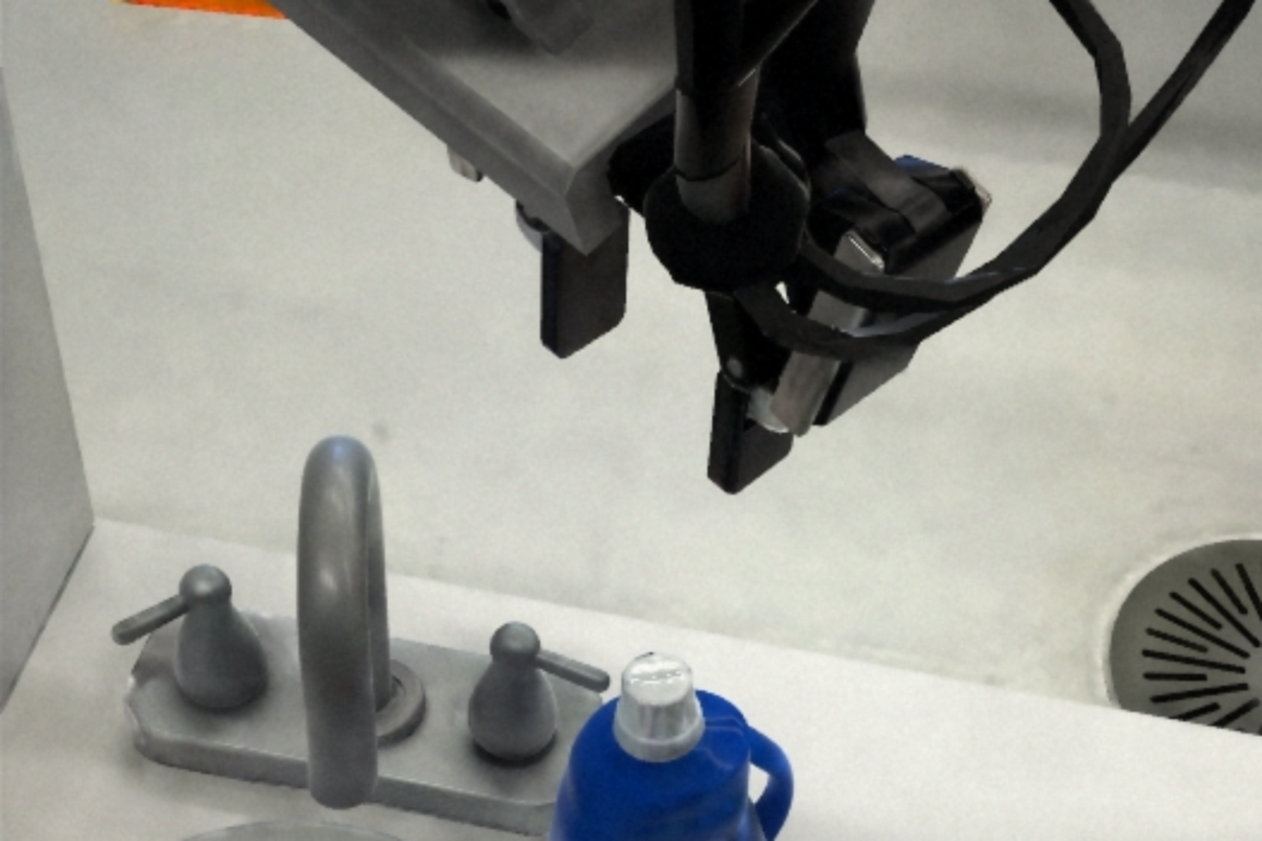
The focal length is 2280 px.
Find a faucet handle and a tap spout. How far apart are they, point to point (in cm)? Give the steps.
Faucet handle: pixel (498, 725), depth ≈ 72.9 cm
Tap spout: pixel (350, 519), depth ≈ 61.5 cm
Gap in the image plane ≈ 7.2 cm
Depth gap = 72.9 − 61.5 = 11.4 cm
Distance = √(gap in the image plane² + depth gap²) = √(7.2² + 11.4²) = 13.5 cm
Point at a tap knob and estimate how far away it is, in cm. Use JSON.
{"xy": [206, 646], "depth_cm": 72.9}
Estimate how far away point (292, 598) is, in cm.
80.2
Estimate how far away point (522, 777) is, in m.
0.738
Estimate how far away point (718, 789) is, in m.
0.649
